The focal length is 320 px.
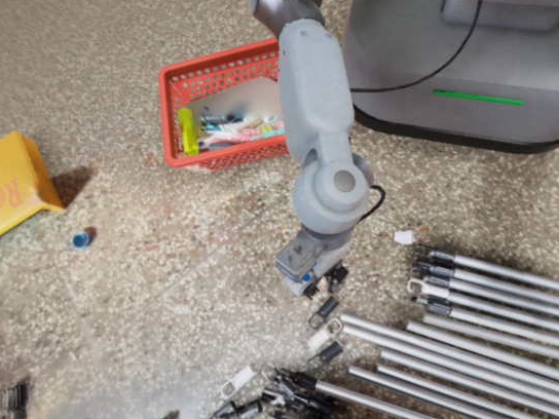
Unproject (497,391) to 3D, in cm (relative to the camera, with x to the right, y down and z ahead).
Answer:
(43.5, 36.2, 60.5)

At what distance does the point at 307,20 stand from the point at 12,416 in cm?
102.9

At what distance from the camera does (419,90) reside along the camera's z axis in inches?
24.71

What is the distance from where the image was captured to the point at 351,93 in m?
0.75

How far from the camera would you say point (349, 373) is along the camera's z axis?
0.66 m

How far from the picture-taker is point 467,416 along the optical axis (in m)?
0.60

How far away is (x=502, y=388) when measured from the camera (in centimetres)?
61.0

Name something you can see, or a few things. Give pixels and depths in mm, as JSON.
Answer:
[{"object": "uncapped gray pole", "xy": [346, 318], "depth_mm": 695}, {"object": "capped gray pole", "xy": [524, 302], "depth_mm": 647}, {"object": "red plastic basket", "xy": [177, 160], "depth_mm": 740}]

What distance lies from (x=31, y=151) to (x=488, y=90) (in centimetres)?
119.8

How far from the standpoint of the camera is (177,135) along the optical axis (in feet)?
2.74

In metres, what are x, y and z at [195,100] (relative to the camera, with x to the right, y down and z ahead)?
(-0.233, -0.306, 0.902)

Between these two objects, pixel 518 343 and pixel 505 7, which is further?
pixel 518 343

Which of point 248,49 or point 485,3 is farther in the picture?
point 248,49

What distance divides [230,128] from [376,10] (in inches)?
16.14

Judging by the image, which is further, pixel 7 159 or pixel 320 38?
pixel 7 159

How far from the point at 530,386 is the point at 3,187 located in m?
1.36

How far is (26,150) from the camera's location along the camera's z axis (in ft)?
3.12

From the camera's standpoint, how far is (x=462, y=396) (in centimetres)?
61.2
